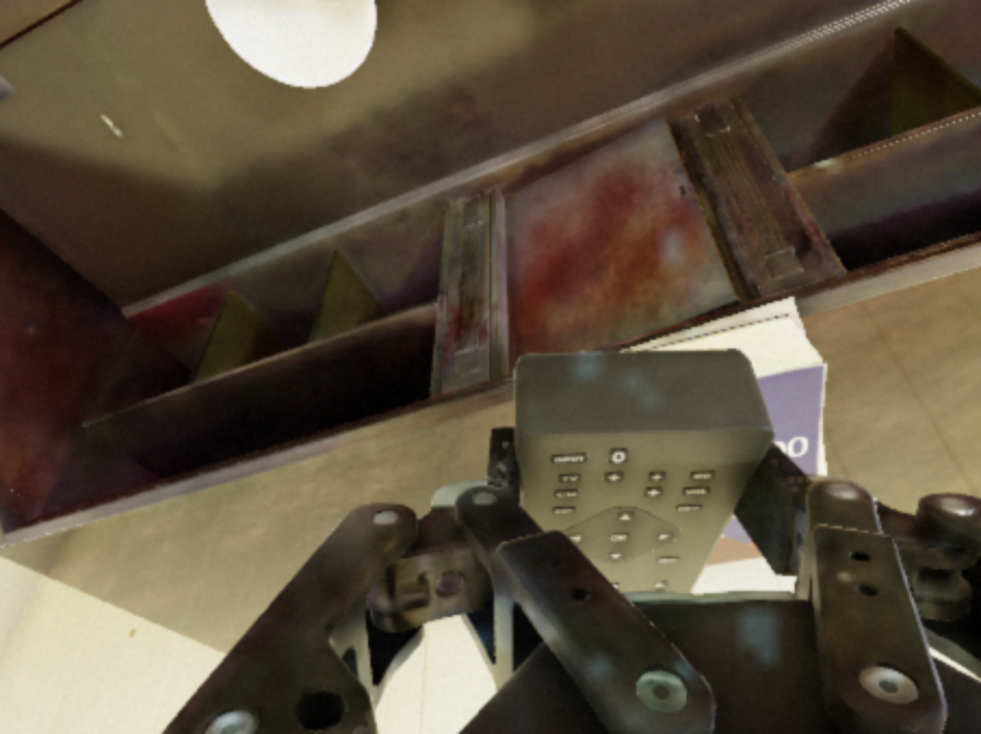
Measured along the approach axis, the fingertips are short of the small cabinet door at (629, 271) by 25.0 centimeters.
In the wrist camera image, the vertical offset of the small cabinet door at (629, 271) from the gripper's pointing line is 1.8 centimeters up.
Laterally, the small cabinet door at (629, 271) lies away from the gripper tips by 4.9 centimeters to the right.
